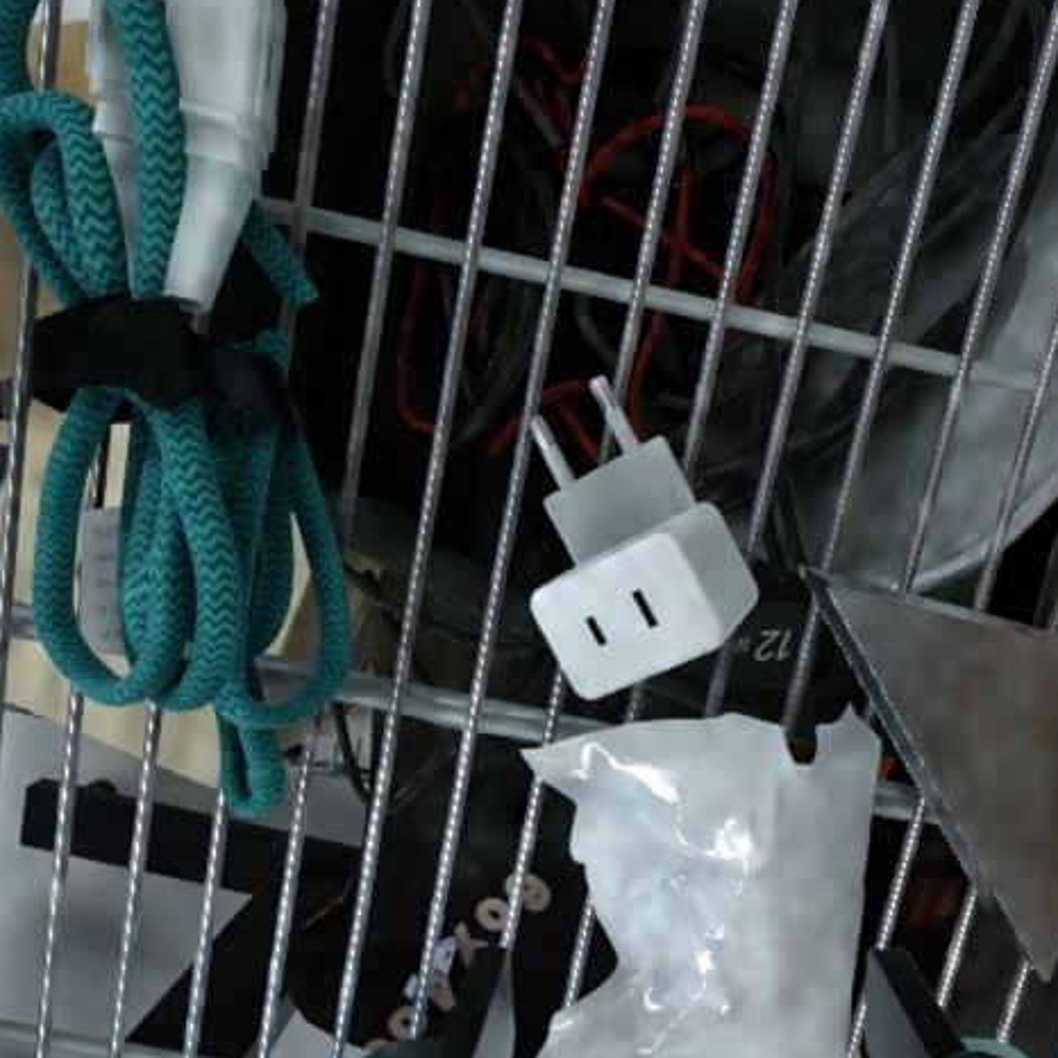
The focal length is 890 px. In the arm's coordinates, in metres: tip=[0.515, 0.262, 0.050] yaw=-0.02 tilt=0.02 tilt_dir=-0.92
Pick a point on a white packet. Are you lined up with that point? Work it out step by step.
White packet: pixel (770, 934)
Going straight down, the gripper lands at: (685, 929)
Offset right in the image ≈ 0.019 m
Offset up in the image ≈ -0.001 m
Image right, in the arm's axes = (cos(yaw), sin(yaw)) = (cos(-0.02), sin(-0.02)) = (1.000, -0.020)
Image up, in the arm's axes = (-sin(yaw), cos(yaw)) = (0.020, 1.000)
Move = offset right · image right + offset up · image up = 0.019 · (1.000, -0.020) + (-0.001) · (0.020, 1.000) = (0.019, -0.001) m
Target = tip + move = (0.515, 0.262) + (0.019, -0.001) = (0.534, 0.261) m
Length of the move = √(0.019² + (-0.001)²) = 0.019 m
Lined up (within 0.02 m)? 0.019 < 0.02, so yes
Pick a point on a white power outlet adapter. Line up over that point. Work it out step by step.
White power outlet adapter: pixel (632, 614)
Going straight down, the gripper lands at: (685, 929)
Offset right in the image ≈ -0.012 m
Offset up in the image ≈ 0.075 m
Image right, in the arm's axes = (cos(yaw), sin(yaw)) = (cos(-0.02), sin(-0.02)) = (1.000, -0.020)
Image up, in the arm's axes = (-sin(yaw), cos(yaw)) = (0.020, 1.000)
Move = offset right · image right + offset up · image up = -0.012 · (1.000, -0.020) + 0.075 · (0.020, 1.000) = (-0.011, 0.075) m
Target = tip + move = (0.515, 0.262) + (-0.011, 0.075) = (0.504, 0.337) m
Length of the move = √((-0.011)² + 0.075²) = 0.076 m
Already lined up (within 0.02 m)? 0.076 ≥ 0.02, so no
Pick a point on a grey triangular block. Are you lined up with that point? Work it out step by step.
Grey triangular block: pixel (1015, 768)
Going straight down, the gripper lands at: (685, 929)
Offset right in the image ≈ 0.070 m
Offset up in the image ≈ 0.041 m
Image right, in the arm's axes = (cos(yaw), sin(yaw)) = (cos(-0.02), sin(-0.02)) = (1.000, -0.020)
Image up, in the arm's axes = (-sin(yaw), cos(yaw)) = (0.020, 1.000)
Move = offset right · image right + offset up · image up = 0.070 · (1.000, -0.020) + 0.041 · (0.020, 1.000) = (0.071, 0.040) m
Target = tip + move = (0.515, 0.262) + (0.071, 0.040) = (0.586, 0.302) m
Length of the move = √(0.071² + 0.040²) = 0.081 m
Lined up (within 0.02 m)? 0.081 ≥ 0.02, so no
